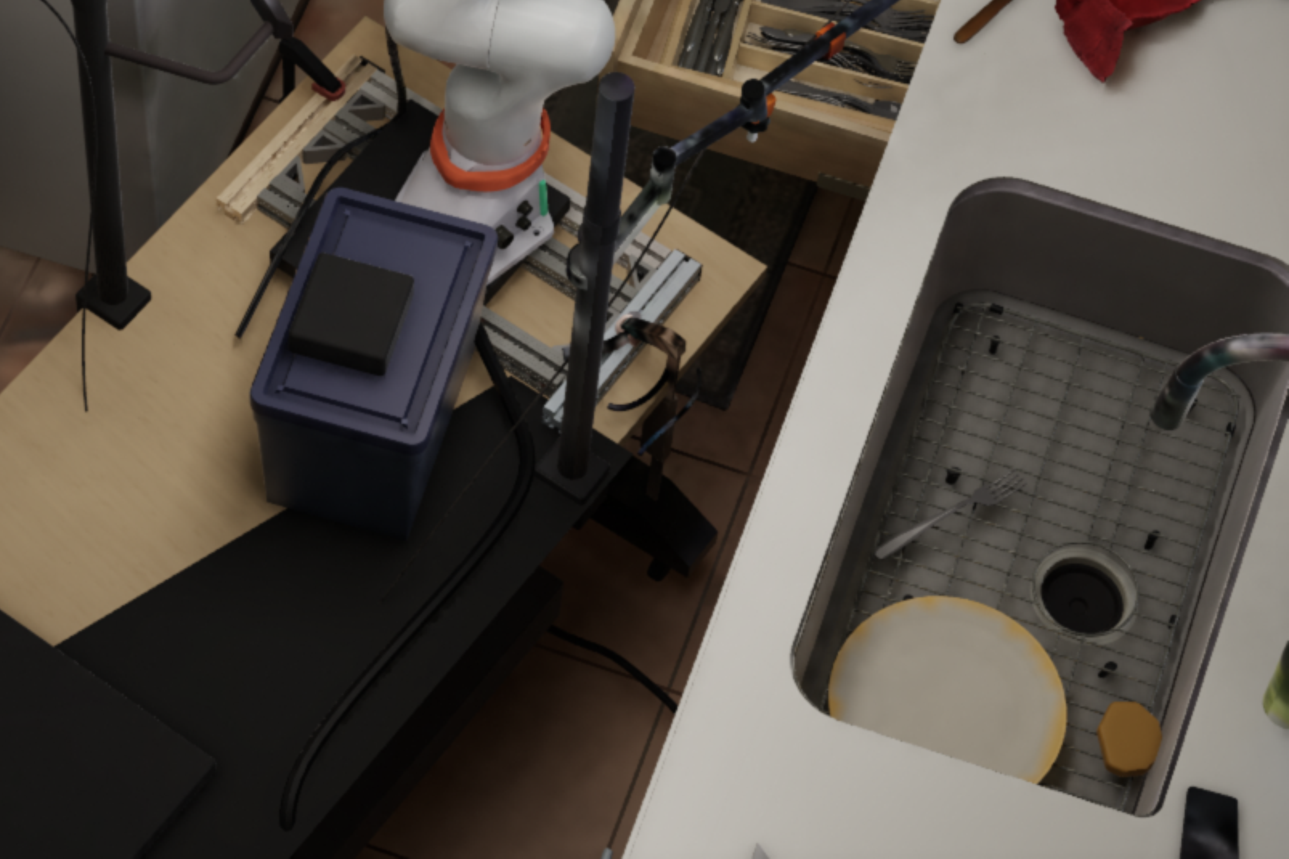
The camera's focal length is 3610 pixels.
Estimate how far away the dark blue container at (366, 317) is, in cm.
402.9
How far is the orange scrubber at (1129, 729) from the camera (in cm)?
413.2
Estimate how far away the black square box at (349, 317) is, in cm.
409.1
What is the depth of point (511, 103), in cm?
401.0
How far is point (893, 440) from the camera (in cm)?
421.1
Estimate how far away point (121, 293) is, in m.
4.185
